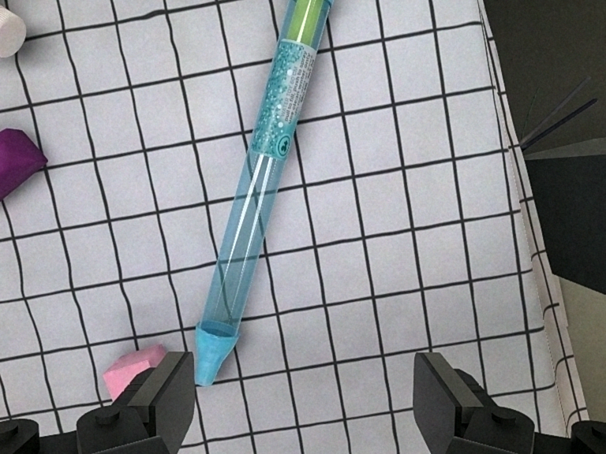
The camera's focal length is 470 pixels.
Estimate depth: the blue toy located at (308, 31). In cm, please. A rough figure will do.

Roughly 32 centimetres

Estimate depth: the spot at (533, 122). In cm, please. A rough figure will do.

Roughly 85 centimetres

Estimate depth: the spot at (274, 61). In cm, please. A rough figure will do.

Roughly 32 centimetres

